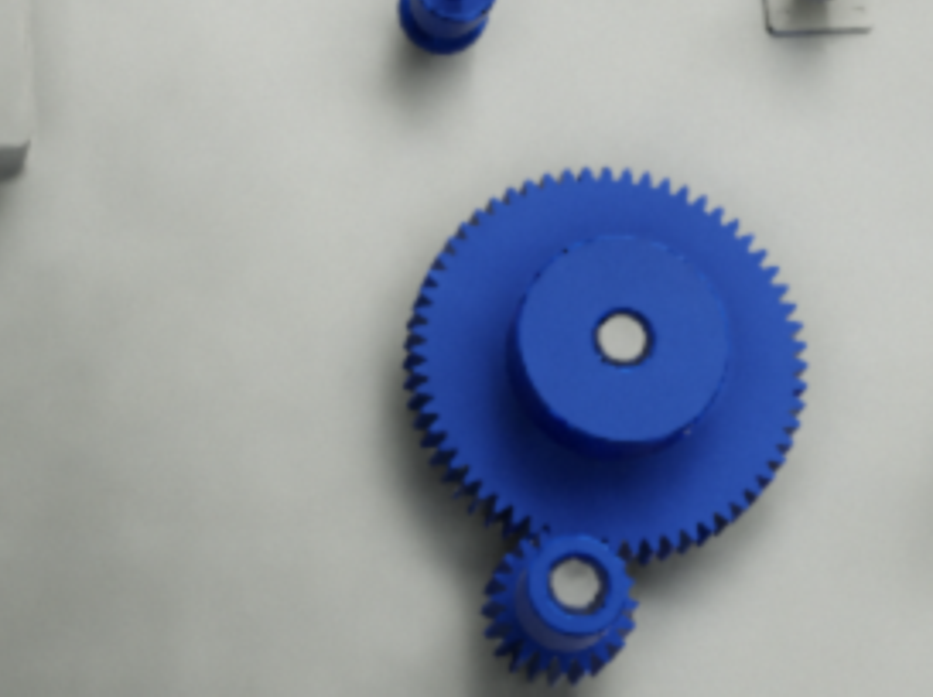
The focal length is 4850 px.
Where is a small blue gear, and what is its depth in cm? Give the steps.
Location: (521, 630)
Opposite edges: (506, 555), (611, 660)
Apparent span = sqrt((611 - 506)^2 + (660 - 555)^2) = 148 px
Real span ≈ 2.2 cm
Depth = focal length * real span / apparent span = 4850 * 2.2 / 148 = 72.1 cm
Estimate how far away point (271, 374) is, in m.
0.757
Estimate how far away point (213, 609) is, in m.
0.744
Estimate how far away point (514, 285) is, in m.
0.755
